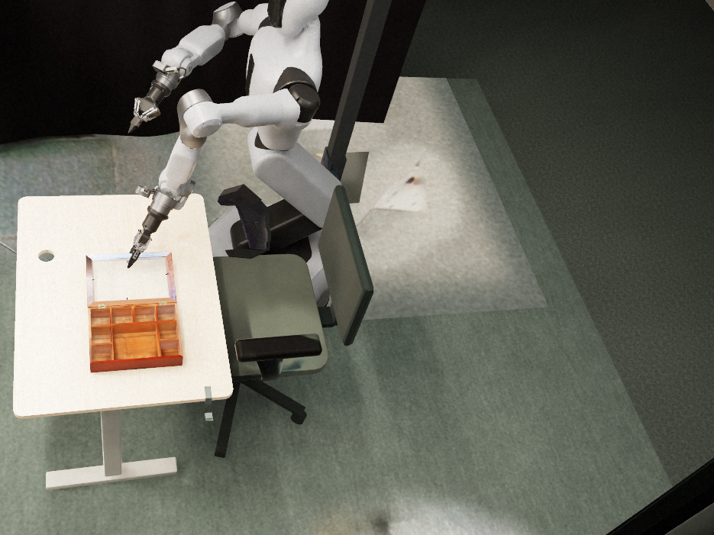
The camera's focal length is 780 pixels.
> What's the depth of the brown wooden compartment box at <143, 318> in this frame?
2.36 meters
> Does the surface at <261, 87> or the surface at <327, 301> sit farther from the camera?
The surface at <327, 301>
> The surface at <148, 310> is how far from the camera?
2.35 meters
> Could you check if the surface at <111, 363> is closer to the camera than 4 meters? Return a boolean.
True
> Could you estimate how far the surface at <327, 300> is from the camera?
3.29 meters
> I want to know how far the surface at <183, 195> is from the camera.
2.40 meters
